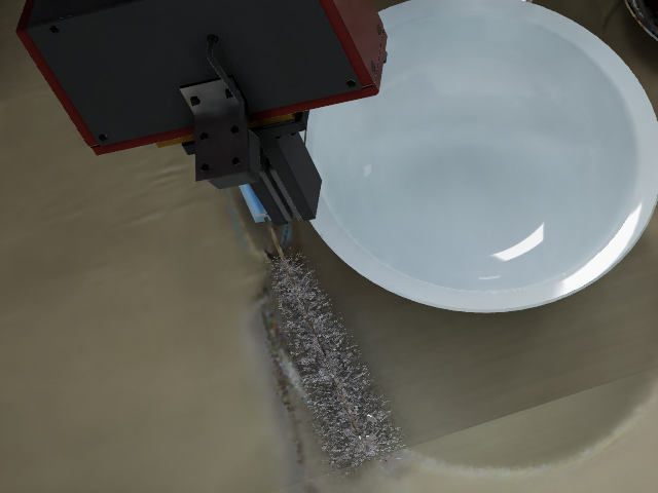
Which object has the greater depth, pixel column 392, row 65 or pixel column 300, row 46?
Pixel column 392, row 65 is more distant.

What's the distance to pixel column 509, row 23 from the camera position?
The depth is 110.8 cm.

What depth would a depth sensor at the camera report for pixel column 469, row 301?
It's about 101.5 cm away.

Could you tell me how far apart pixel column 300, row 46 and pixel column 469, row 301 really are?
approx 19.4 cm

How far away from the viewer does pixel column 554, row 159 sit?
111.6 cm or so.

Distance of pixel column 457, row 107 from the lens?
That's 113.1 cm.

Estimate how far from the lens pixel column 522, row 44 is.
The depth is 111.6 cm.

